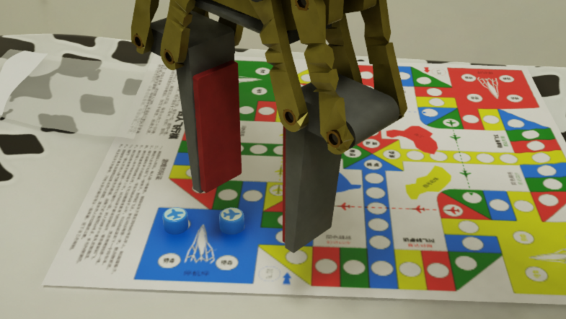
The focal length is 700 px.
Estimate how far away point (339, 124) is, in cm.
22.2
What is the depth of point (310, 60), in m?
0.217
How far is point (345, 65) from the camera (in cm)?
24.8
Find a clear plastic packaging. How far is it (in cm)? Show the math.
Pixel: (52, 101)
Edge pixels: (13, 90), (147, 101)
Size in pixels = √((147 - 13)² + (101 - 90)²) = 134 px
Physical size ≈ 8.8 cm
Depth = focal length · physical size / size in pixels = 700 · 8.8 / 134 = 46.0 cm
